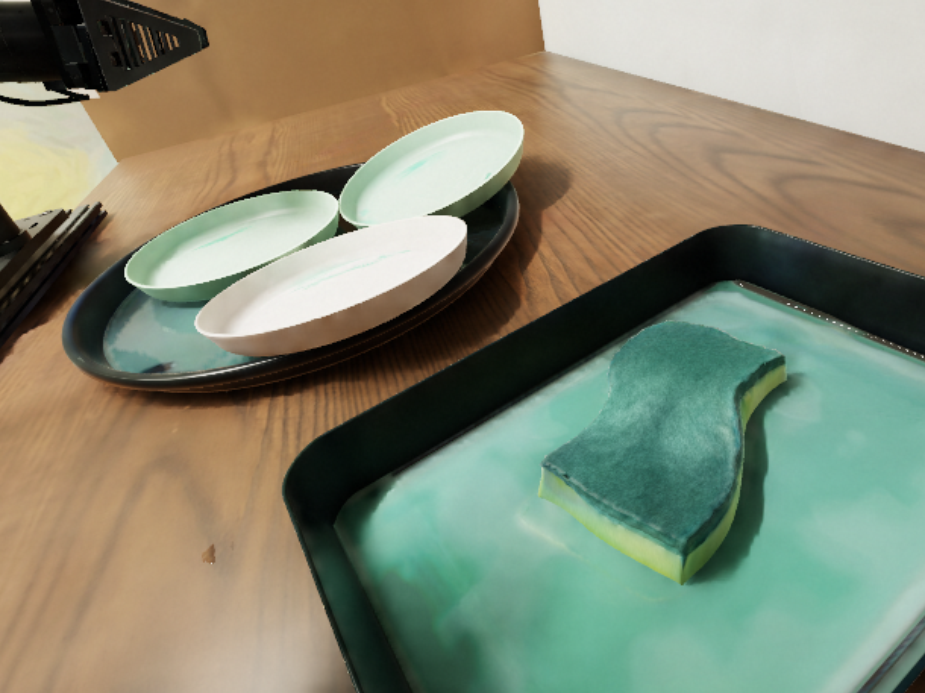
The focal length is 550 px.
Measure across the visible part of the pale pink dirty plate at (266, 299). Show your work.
Physical size: about 15.9 cm
Edges: (206, 336), (466, 241)
Size in the image = sqrt((466 - 206)^2 + (336 - 241)^2) = 277 px
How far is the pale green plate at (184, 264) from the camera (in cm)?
48.7
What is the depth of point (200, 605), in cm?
22.4
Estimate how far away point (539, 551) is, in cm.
20.4
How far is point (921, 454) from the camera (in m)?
0.209
